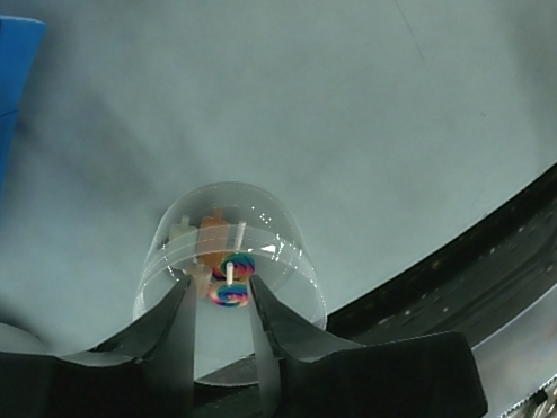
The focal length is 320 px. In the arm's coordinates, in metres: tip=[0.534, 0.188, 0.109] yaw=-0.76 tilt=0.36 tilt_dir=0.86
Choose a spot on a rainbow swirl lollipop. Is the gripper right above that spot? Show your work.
Rainbow swirl lollipop: at (219, 295)
Spot straight below the gripper: (220, 244)
Offset right in the picture ≈ -0.003 m
Offset up in the picture ≈ -0.036 m
Picture right, in the arm's axes = (cos(yaw), sin(yaw)) = (cos(-0.76), sin(-0.76)) = (0.725, -0.689)
Picture up, in the arm's axes = (-sin(yaw), cos(yaw)) = (0.689, 0.725)
Move = offset right × picture right + offset up × picture up = -0.003 × (0.725, -0.689) + (-0.036) × (0.689, 0.725) = (-0.027, -0.024) m
New position = tip + move = (0.534, 0.188) + (-0.027, -0.024) = (0.507, 0.164) m
Length of the move = √((-0.027)² + (-0.024)²) = 0.036 m
Lined up (within 0.02 m)? 0.036 ≥ 0.02, so no
